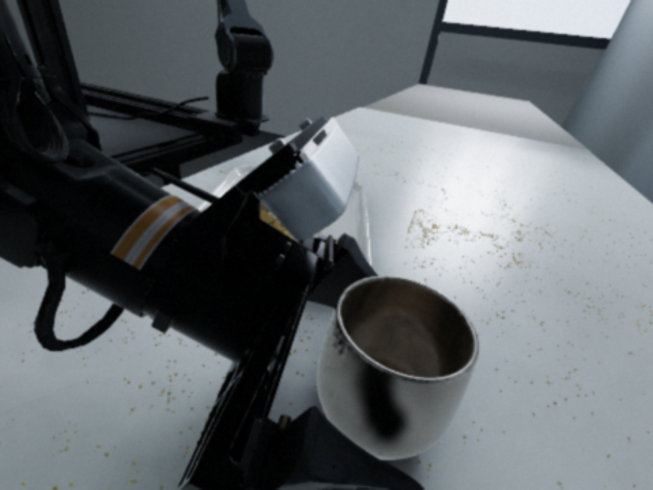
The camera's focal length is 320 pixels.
How far apart are the metal cup at (400, 331) and the spot at pixel (207, 249) in real space, point to point? No need to be exact. Answer: Looks like 13cm.
How far apart are the spot at pixel (566, 459) and the spot at pixel (610, 222) in real space, point to point? No need to be exact. Answer: Looks like 45cm.
How far apart are the spot at pixel (433, 385) and the spot at pixel (157, 368) in real space, point to point? No need to be exact. Answer: Looks like 17cm.
How far apart are the spot at pixel (400, 296) and the spot at pixel (221, 247) in real space, point to point? No need to be exact. Answer: Looks like 11cm.
Which is farther away in this picture, the metal cup at (400, 331) or the spot at pixel (221, 247)? Answer: The metal cup at (400, 331) is more distant.
How far back from the lens is the spot at pixel (610, 222)? No need to be exact. Answer: Roughly 50cm.
If I'm looking through this camera, how far away is the spot at pixel (207, 249)? No need to be exact. Answer: About 12cm.
